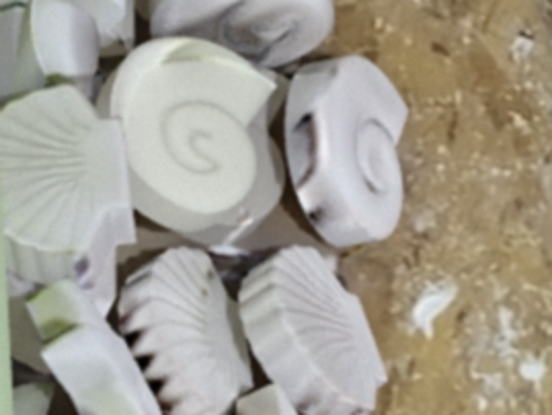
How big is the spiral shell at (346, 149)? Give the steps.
Physical size ≈ 7.4 cm
Edge pixels: (346, 55), (346, 246)
Size in pixels = 246 - 55 = 191 px
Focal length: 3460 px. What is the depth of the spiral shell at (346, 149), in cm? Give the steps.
Depth = focal length * physical size / size in pixels = 3460 * 7.4 / 191 = 134.1 cm
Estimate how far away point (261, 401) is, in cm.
126.8
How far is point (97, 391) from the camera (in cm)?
122.2
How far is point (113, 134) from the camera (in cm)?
127.0
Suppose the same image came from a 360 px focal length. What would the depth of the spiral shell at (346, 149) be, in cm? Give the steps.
Depth = focal length * physical size / size in pixels = 360 * 7.4 / 191 = 13.9 cm
